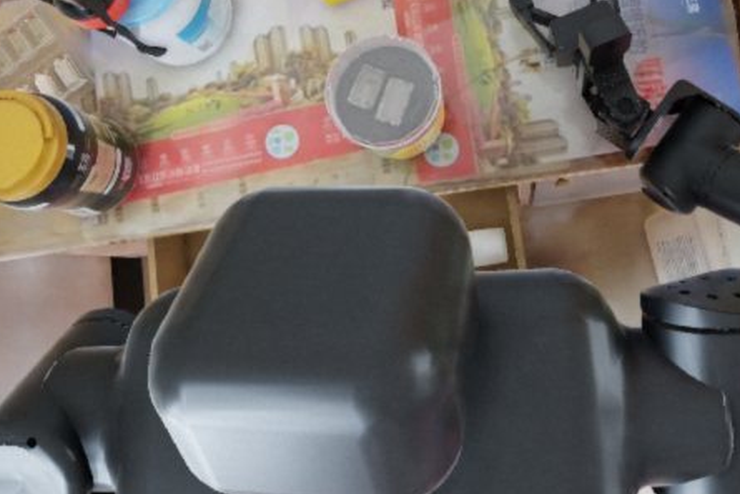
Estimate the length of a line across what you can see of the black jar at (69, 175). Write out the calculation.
Real span ≈ 12.7 cm
Edges: (57, 209), (92, 114)
Apparent span = √((92 - 57)² + (209 - 114)²) = 101 px
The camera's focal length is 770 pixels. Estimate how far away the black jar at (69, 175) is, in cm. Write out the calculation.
Depth = focal length × real span / apparent span = 770 × 12.7 / 101 = 96.8 cm
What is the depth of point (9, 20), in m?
1.11
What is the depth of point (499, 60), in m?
1.01
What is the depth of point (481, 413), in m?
0.46
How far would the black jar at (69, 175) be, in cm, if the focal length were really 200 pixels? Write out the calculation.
Depth = focal length × real span / apparent span = 200 × 12.7 / 101 = 25.1 cm
